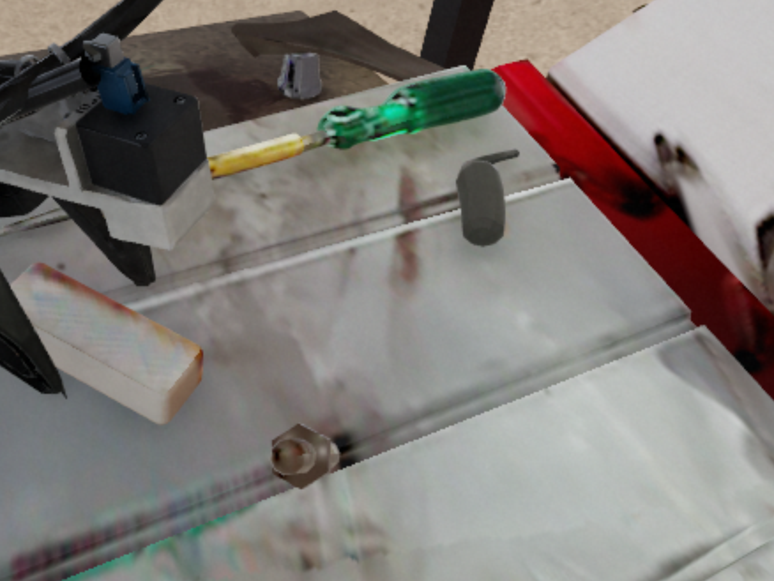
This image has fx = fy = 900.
Of the green handled screwdriver located at x=428, y=99 and the upright bolt located at x=304, y=447, the one with the larger depth is the green handled screwdriver.
Side to side, the width of the upright bolt located at x=304, y=447 is about 1.0 in.
Checking the dark grey curved strip located at x=341, y=36 against the whitish rectangular block located at x=78, y=338, the one with less depth is the whitish rectangular block.
